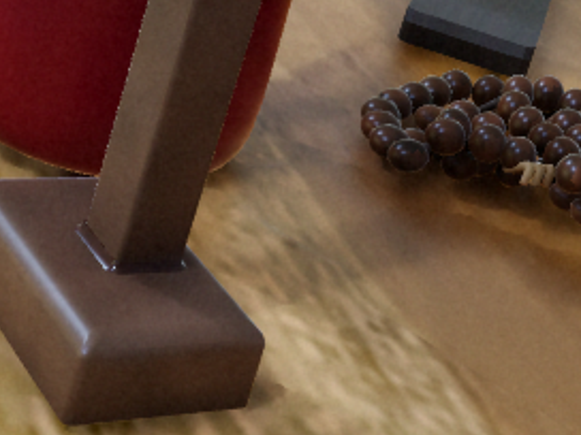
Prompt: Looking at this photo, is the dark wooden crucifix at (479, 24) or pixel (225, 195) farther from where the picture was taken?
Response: the dark wooden crucifix at (479, 24)

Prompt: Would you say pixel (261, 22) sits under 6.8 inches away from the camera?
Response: no

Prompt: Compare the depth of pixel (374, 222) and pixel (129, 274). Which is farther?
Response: pixel (374, 222)

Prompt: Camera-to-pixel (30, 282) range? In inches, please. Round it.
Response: 10 inches

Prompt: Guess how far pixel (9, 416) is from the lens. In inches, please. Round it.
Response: 10 inches

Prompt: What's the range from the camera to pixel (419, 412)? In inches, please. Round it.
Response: 11 inches

